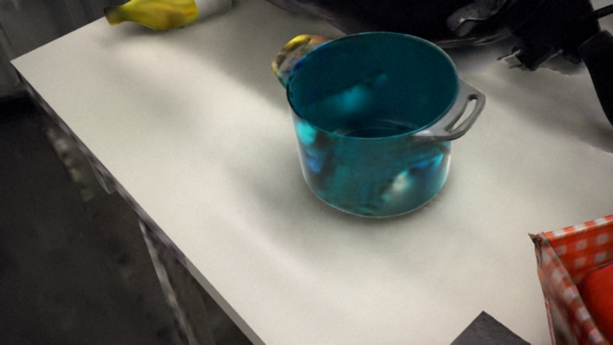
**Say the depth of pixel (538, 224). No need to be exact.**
around 43cm

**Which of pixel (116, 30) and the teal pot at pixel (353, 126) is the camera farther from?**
pixel (116, 30)

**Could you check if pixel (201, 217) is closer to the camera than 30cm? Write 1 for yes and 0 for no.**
0

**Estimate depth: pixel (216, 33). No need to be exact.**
around 63cm

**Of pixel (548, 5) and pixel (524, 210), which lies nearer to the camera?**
pixel (524, 210)

